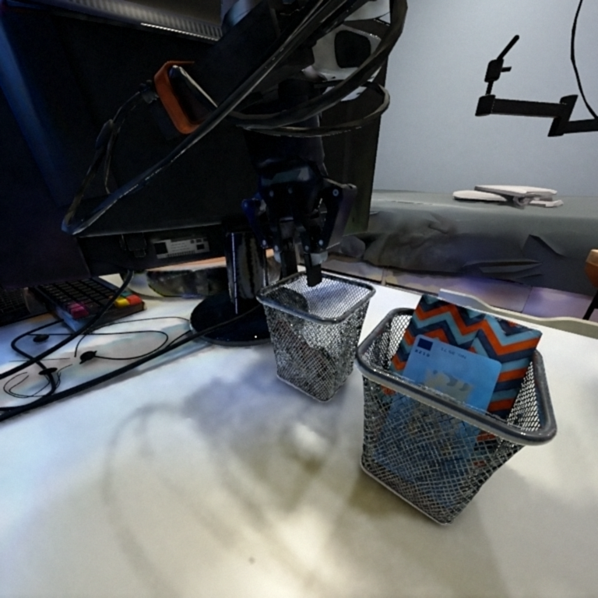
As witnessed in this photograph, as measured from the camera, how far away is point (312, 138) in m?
0.220

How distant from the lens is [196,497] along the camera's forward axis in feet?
0.612

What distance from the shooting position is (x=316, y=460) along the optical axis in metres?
0.210

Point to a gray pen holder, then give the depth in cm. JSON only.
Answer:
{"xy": [322, 396], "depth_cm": 26.8}

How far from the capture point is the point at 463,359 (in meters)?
0.179

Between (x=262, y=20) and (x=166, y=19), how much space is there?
230 millimetres

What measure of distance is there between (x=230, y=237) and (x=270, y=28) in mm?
256

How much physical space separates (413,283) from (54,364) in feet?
5.758

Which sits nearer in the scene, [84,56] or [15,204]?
[84,56]

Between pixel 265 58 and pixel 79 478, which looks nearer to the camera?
pixel 265 58

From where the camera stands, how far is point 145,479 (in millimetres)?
198

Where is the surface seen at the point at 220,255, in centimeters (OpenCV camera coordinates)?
(-12.3, -6.8, 39.6)

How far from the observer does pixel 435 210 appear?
1.534 meters

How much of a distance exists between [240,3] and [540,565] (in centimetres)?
42.0

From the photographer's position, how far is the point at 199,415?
252 mm

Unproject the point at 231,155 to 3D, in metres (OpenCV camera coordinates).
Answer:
(-0.086, -0.183, 0.319)

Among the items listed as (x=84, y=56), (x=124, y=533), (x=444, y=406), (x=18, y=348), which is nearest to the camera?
(x=444, y=406)

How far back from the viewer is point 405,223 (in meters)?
1.582
